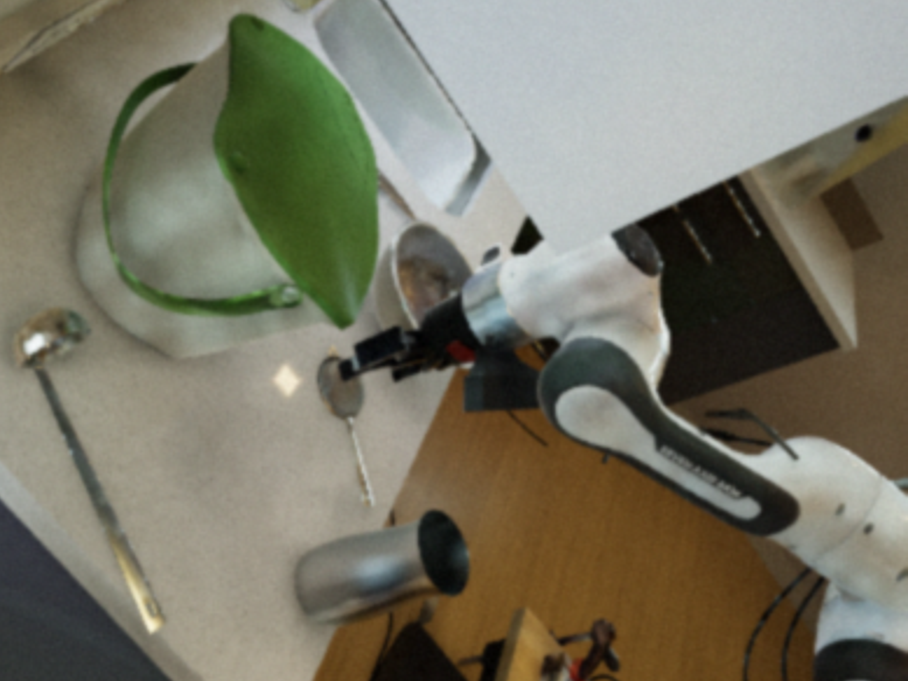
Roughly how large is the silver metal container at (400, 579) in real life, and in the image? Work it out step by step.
True size ≈ 17.2 cm
Edges: (296, 593), (466, 546)
Size in the image = sqrt((466 - 296)^2 + (593 - 546)^2) = 176 px
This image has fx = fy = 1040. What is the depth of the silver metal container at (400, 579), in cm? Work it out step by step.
Distance = focal length * true size / size in the image = 1040 * 17.2 / 176 = 101.6 cm
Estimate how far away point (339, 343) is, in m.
1.230
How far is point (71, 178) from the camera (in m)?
1.007
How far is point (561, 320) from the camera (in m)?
1.004
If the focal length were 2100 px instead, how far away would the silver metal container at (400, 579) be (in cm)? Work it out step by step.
Distance = focal length * true size / size in the image = 2100 * 17.2 / 176 = 205.2 cm
